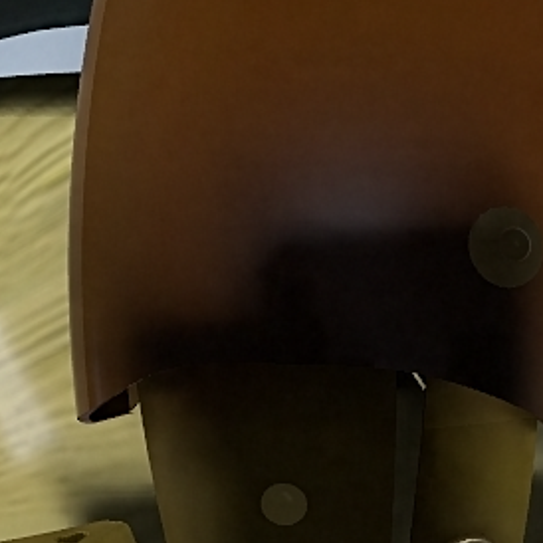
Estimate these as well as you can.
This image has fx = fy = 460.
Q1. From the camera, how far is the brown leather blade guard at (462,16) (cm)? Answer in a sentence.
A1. The camera is separated from the brown leather blade guard at (462,16) by 6 cm.

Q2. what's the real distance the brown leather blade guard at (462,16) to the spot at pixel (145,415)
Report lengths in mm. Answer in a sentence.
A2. The actual distance between the brown leather blade guard at (462,16) and the spot at pixel (145,415) is close to 85 mm.

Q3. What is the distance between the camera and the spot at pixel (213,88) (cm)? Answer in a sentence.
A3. The spot at pixel (213,88) appears at a camera distance of 6 cm.

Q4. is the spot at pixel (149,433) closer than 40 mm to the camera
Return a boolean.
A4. False

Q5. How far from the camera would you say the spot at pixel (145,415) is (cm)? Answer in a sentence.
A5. The spot at pixel (145,415) is at a depth of 8 cm.

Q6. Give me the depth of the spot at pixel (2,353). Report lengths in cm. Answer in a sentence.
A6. The spot at pixel (2,353) is at a depth of 12 cm.

